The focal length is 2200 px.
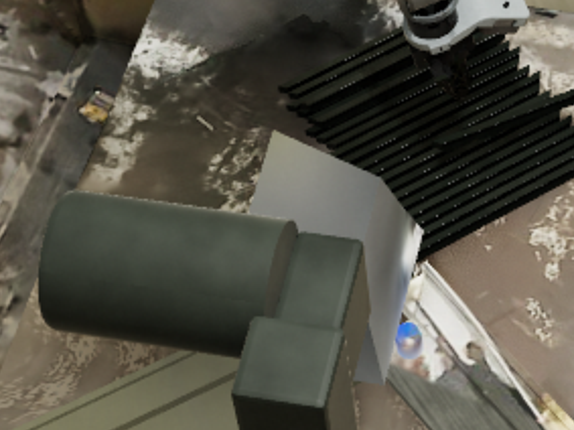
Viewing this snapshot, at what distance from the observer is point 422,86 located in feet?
7.699

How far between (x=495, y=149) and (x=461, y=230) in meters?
0.108

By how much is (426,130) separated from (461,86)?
0.116 meters

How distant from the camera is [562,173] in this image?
2262 mm

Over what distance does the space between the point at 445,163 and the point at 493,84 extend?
0.375 ft

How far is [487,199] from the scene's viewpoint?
2251 millimetres

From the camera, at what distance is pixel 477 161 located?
2.289 m

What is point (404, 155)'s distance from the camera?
229.5 centimetres

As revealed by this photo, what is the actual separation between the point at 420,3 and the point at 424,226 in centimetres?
26.7

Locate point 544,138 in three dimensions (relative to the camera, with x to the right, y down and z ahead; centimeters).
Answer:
(26.9, -7.9, 229.7)

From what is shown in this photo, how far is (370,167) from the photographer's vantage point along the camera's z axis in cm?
229.5

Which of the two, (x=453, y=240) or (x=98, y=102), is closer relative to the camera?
(x=453, y=240)

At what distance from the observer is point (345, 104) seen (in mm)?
2329

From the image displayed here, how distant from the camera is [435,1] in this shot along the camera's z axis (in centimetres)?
209.1

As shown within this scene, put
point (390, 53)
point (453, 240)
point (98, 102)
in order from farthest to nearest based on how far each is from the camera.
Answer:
point (98, 102)
point (390, 53)
point (453, 240)

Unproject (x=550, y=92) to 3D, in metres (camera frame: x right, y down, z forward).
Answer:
(0.279, -0.130, 2.327)

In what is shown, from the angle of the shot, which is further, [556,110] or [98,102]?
[98,102]
